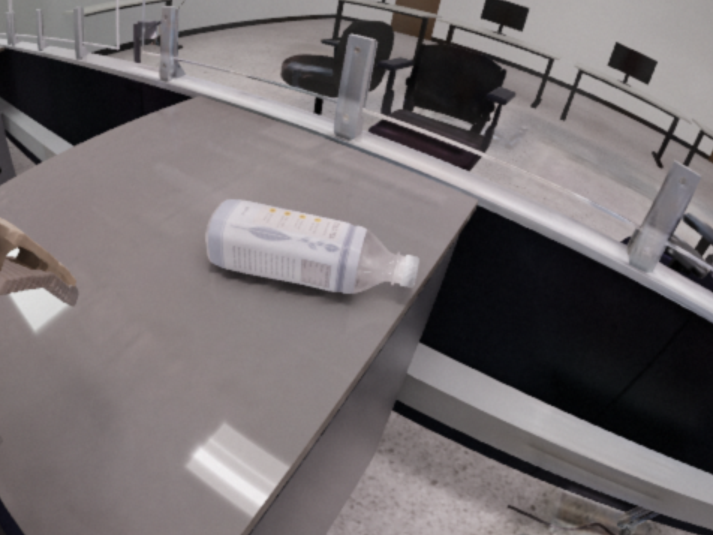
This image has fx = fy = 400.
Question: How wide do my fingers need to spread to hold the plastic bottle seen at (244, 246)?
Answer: 65 mm

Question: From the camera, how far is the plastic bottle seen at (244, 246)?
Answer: 343 mm

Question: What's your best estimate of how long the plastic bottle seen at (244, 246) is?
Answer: 189 mm

